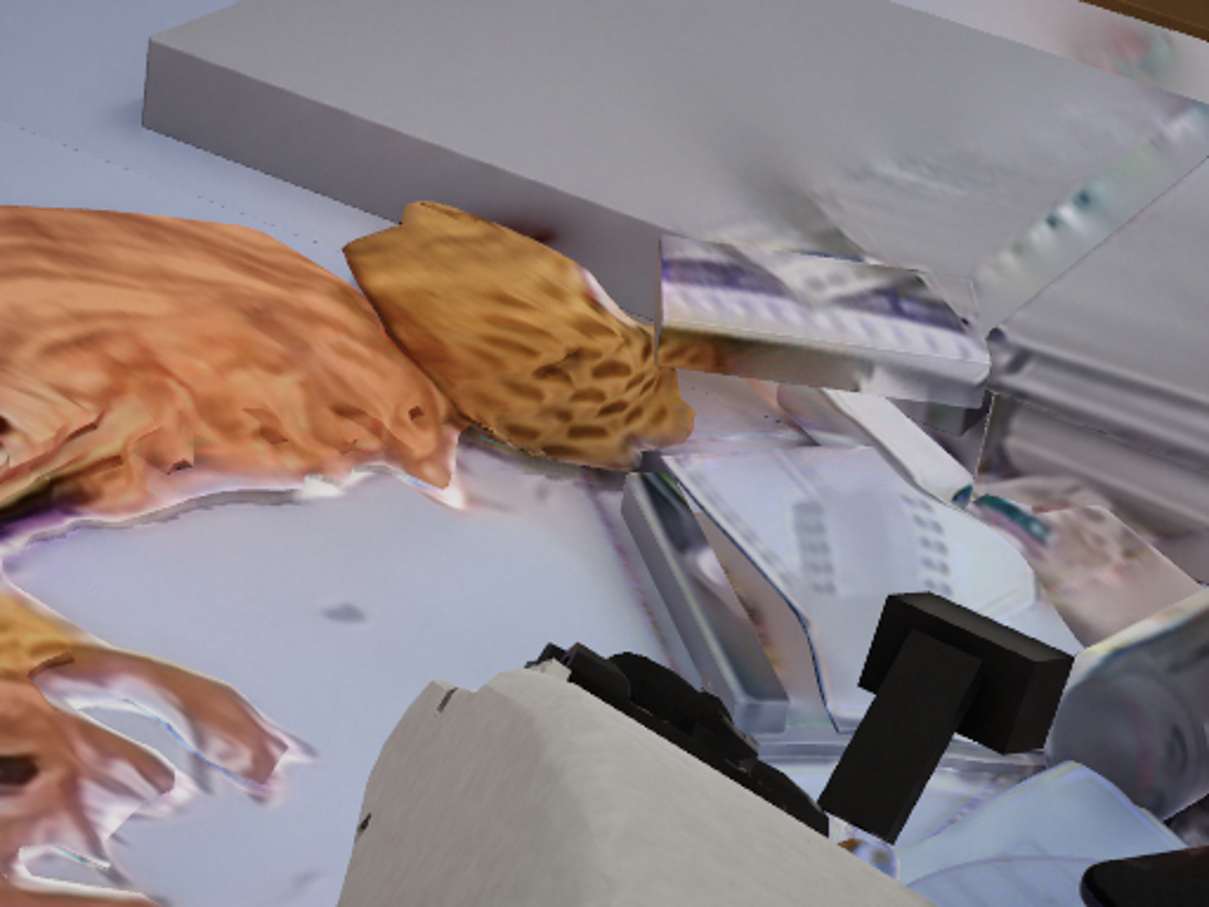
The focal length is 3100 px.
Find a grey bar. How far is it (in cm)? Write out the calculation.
Pixel: (702, 634)
Opposite edges: (673, 619), (731, 588)
Apparent size = sqrt((731 - 673)^2 + (619 - 588)^2) = 66 px
Physical size: about 2.7 cm
Depth = focal length * physical size / apparent size = 3100 * 2.7 / 66 = 126.8 cm
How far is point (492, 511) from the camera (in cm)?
132.0
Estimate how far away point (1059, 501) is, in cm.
137.5
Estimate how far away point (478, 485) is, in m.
1.34
